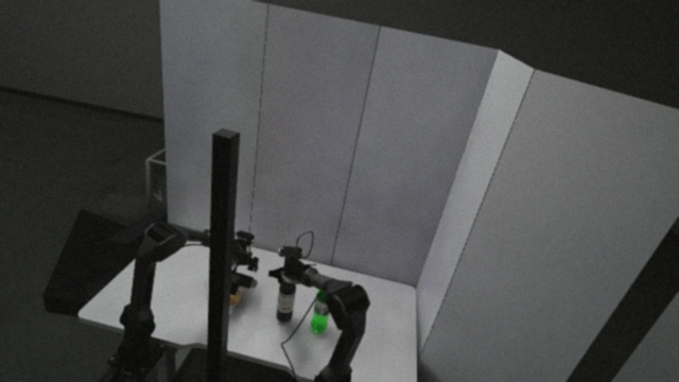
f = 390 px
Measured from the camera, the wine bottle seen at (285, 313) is 1.44 metres away.
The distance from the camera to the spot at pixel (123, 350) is 1.16 metres.
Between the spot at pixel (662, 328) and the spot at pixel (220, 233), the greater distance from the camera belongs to the spot at pixel (662, 328).
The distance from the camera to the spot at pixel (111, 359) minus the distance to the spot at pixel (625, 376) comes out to -0.74 metres.
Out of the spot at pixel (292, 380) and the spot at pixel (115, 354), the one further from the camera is the spot at pixel (292, 380).
